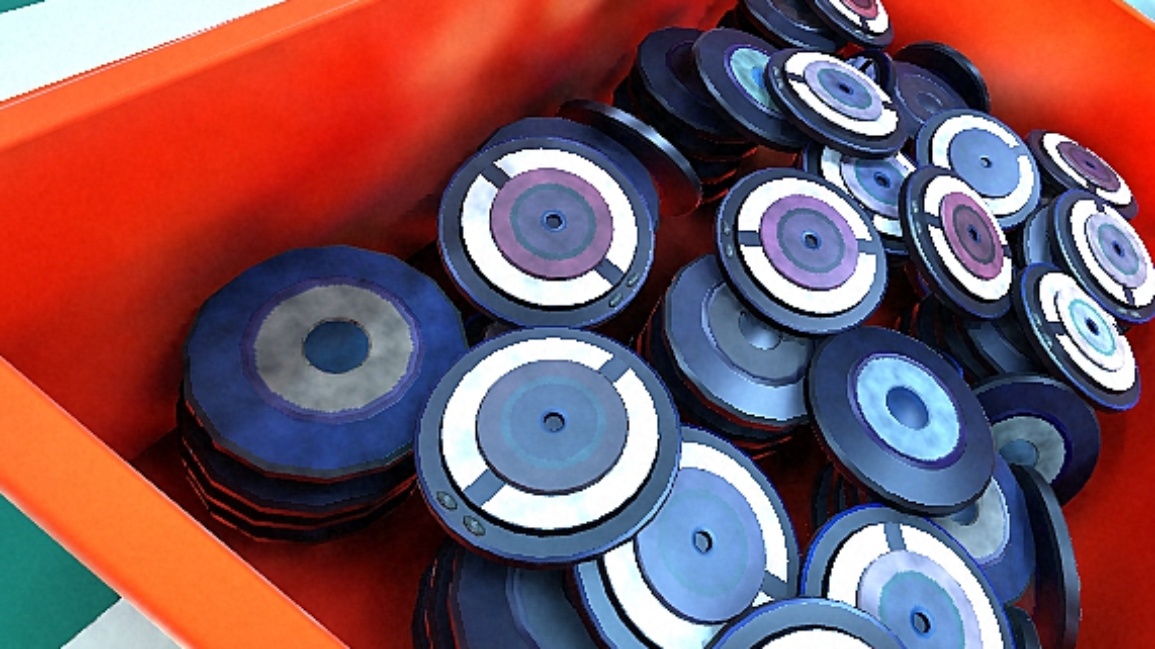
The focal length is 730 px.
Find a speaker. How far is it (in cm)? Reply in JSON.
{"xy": [836, 7], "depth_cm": 27.7}
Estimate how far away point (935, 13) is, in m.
0.302
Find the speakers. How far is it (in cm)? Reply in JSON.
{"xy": [282, 445], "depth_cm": 12.8}
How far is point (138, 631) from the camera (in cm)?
13.8
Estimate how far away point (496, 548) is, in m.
0.123
